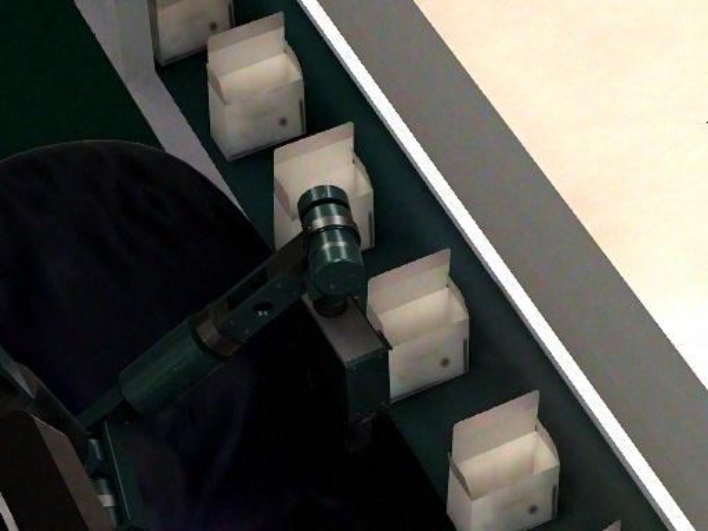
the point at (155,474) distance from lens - 2.33 m
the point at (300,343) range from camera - 2.24 m
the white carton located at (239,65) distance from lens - 2.75 m
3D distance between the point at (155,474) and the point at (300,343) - 0.22 m
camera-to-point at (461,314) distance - 2.52 m
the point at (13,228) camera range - 2.53 m
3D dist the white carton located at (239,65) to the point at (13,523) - 1.34 m
